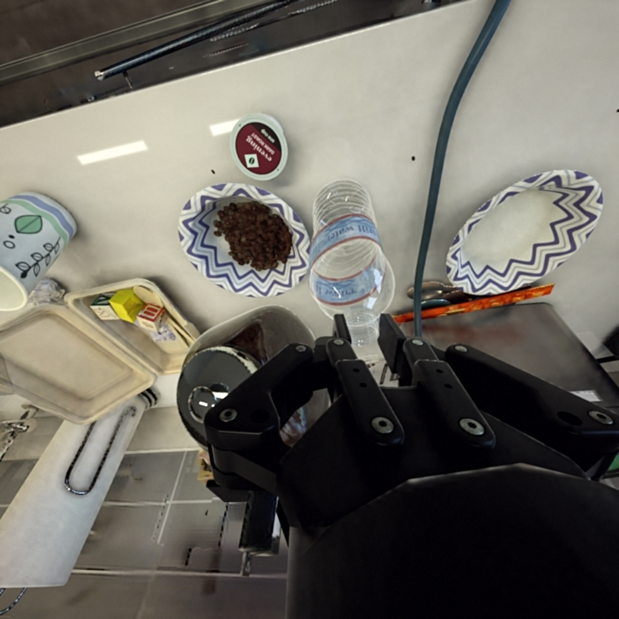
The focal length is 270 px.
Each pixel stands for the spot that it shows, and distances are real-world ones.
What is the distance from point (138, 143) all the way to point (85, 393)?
1.461 feet

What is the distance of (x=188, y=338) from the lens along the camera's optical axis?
477 millimetres

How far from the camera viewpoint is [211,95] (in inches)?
9.41

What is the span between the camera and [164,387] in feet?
2.059

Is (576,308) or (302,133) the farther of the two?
(576,308)

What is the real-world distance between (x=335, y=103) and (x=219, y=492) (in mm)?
565

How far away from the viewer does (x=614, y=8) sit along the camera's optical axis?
19.9 centimetres

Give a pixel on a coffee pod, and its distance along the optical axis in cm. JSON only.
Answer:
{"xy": [263, 135], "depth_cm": 22.2}

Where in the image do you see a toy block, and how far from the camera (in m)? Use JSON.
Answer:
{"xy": [101, 310], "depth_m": 0.391}

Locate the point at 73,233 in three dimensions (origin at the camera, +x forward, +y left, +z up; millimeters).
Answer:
(329, 288, 93)

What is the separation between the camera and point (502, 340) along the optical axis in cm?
37.8

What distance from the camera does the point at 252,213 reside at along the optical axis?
1.008ft

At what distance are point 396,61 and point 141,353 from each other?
535 mm

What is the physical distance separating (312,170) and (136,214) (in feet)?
0.705

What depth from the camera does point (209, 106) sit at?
0.245m

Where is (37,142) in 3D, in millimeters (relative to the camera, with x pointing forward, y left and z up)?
(268, 270, 165)

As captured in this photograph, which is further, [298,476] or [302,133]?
[302,133]

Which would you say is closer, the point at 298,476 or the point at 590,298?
the point at 298,476

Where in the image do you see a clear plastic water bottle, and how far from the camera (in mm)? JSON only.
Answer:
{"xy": [338, 287], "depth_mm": 182}

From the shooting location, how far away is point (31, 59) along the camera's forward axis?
0.254 metres
